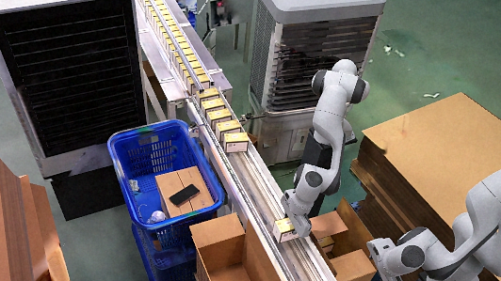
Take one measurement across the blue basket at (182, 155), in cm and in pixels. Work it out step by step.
Actual size ~ 74.5 cm
Edge pixels: (150, 124), (189, 242)
Size in pixels = sqrt((189 - 150)**2 + (242 - 124)**2) = 124 px
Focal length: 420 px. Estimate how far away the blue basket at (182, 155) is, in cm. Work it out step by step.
Depth = focal length * actual size / size in pixels = 420 * 74.5 / 124 = 252.3 cm
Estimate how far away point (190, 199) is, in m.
2.271
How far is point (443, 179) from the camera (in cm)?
213.8
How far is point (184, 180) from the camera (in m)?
2.356
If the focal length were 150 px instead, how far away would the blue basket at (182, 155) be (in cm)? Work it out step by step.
Depth = focal length * actual size / size in pixels = 150 * 74.5 / 124 = 90.1 cm
